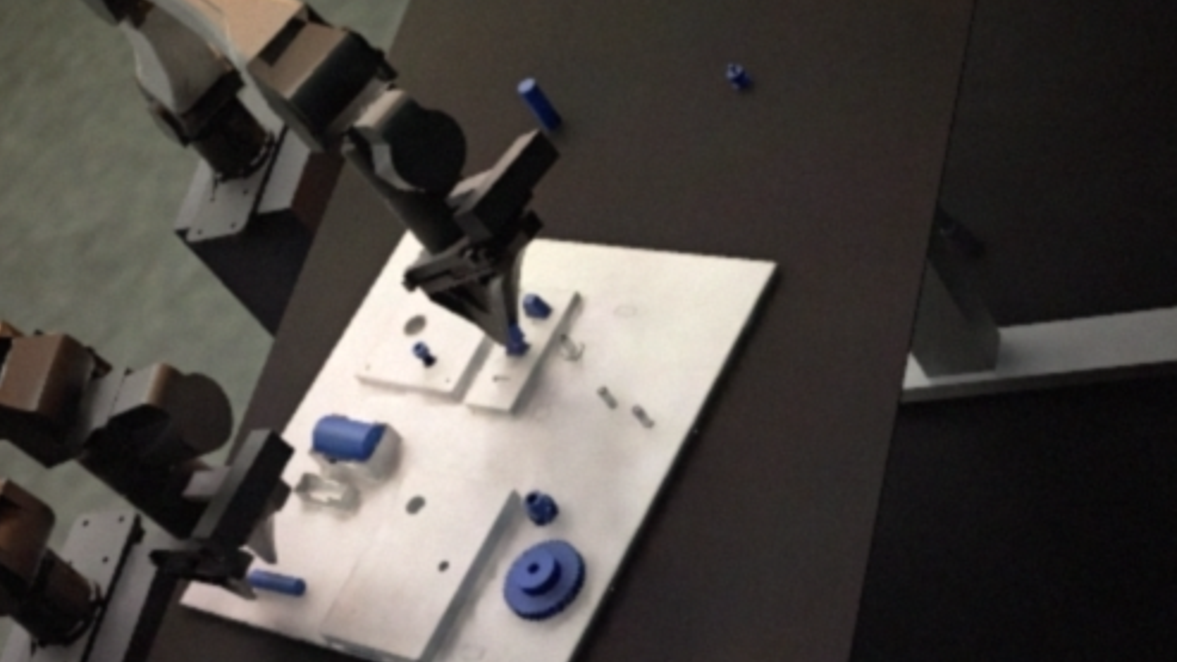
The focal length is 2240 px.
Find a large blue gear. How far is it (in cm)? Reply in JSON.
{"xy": [559, 569], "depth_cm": 157.8}
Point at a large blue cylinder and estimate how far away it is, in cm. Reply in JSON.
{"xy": [352, 433], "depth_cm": 175.0}
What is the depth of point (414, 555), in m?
1.660
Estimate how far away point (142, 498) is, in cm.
160.3
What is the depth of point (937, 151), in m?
1.669
